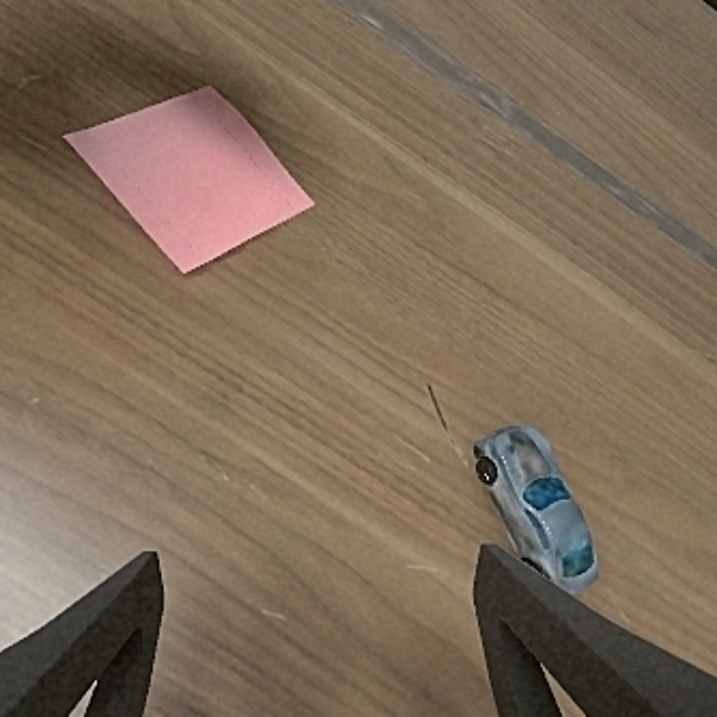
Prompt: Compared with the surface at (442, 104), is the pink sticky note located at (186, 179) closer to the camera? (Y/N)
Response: Y

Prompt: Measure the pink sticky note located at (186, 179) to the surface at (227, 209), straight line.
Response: 2.1 cm

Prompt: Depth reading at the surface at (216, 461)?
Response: 18.9 cm

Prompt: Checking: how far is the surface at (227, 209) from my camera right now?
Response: 23.6 cm

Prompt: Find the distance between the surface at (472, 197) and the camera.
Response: 30.1 cm

